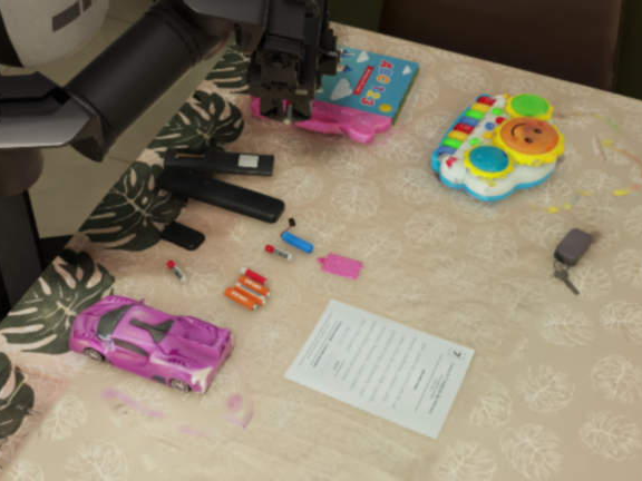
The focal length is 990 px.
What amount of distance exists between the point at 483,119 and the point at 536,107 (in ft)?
0.300

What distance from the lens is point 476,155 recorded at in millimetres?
1536

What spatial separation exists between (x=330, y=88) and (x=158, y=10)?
2.406ft

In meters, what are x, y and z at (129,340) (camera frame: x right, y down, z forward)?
(-0.246, 0.129, 1.274)

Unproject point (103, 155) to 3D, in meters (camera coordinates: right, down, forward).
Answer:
(-0.217, -0.085, 0.983)

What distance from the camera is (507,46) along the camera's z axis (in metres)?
2.006

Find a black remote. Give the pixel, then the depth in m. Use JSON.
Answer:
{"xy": [176, 154], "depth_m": 1.592}

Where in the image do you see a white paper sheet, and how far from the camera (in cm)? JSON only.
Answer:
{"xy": [392, 352], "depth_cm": 133.5}

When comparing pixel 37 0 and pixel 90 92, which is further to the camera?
pixel 37 0

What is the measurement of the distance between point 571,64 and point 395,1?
1.248 feet

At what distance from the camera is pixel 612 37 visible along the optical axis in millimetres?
1935

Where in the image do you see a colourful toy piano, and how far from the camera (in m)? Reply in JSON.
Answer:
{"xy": [517, 150], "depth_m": 1.547}

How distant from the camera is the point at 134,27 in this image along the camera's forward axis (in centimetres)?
100.9

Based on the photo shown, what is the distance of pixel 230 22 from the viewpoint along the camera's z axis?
1.024 m

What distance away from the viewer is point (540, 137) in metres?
1.559

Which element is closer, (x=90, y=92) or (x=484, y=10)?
(x=90, y=92)

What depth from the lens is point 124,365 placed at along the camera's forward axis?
1.291m

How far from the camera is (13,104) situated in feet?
3.031

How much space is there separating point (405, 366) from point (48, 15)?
25.69 inches

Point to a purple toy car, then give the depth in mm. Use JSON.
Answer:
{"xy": [153, 336], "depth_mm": 1276}

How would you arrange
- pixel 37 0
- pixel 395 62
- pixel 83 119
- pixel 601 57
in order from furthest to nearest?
pixel 601 57
pixel 395 62
pixel 37 0
pixel 83 119
